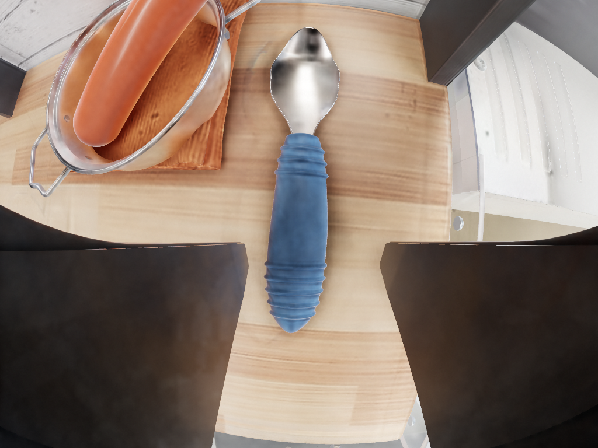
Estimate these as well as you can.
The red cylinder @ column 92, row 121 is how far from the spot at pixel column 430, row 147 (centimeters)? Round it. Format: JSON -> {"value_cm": 15}
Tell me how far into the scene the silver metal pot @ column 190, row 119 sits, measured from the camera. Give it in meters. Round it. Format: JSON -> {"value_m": 0.09}
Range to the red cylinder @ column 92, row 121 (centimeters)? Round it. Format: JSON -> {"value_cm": 8}
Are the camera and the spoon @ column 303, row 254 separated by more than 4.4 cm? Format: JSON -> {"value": true}
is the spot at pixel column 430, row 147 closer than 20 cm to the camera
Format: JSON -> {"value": true}
